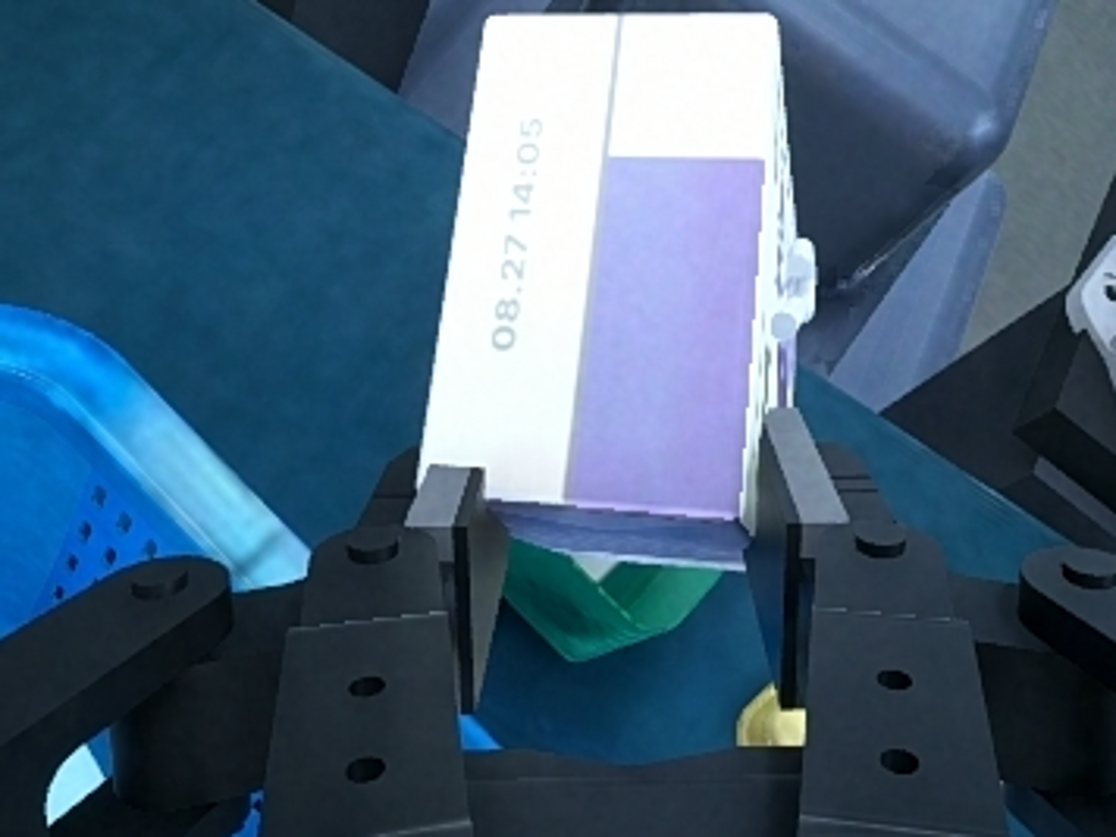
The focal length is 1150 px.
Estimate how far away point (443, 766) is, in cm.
7.2
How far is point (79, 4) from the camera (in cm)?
38.7
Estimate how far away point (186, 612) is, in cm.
9.9
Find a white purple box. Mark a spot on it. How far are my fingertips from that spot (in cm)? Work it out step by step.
Where the fingertips would meet: pixel (625, 496), depth ≈ 15.0 cm
White purple box: pixel (644, 440), depth ≈ 13.0 cm
Forward = object depth - fingertip depth = 13.0 - 15.0 = -2.0 cm
Right of the fingertips ≈ 0.2 cm
Down from the fingertips ≈ -1.0 cm
Total distance = √(forward² + right² + down²) = √((-2.0)² + 0.2² + (-1.0)²) = 2.2 cm
